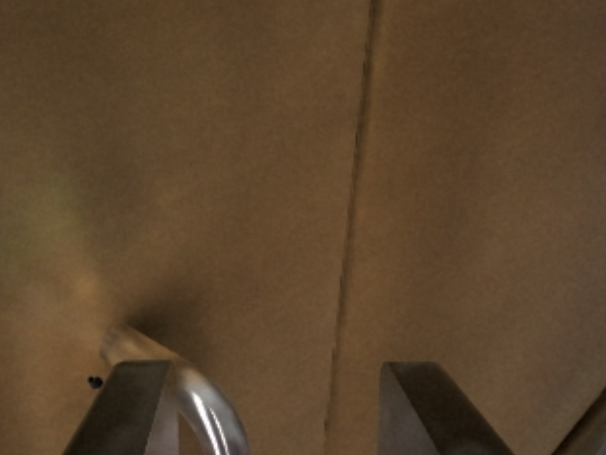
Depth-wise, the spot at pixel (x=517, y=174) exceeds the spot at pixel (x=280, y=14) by 5.4 inches.
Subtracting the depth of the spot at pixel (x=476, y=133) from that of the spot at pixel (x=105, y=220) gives -4.6 inches.
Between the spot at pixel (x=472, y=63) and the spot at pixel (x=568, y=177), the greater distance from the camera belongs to the spot at pixel (x=568, y=177).
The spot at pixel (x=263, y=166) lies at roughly 6.3 inches from the camera.
